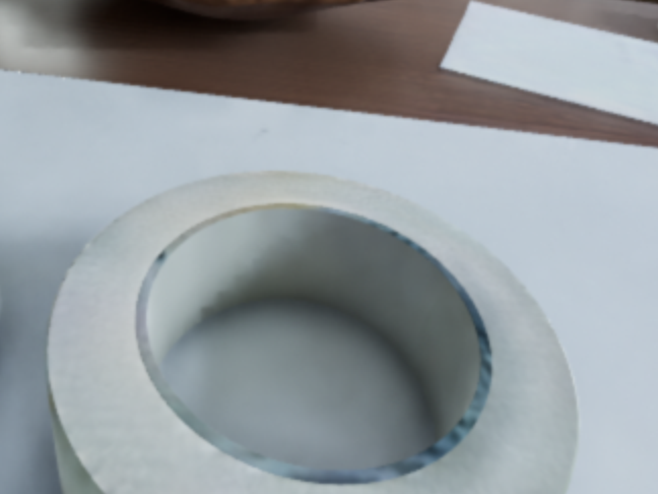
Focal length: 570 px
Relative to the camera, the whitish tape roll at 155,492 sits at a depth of 0.10 metres.
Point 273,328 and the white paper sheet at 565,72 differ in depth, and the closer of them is point 273,328.
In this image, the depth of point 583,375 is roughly 0.19 metres.
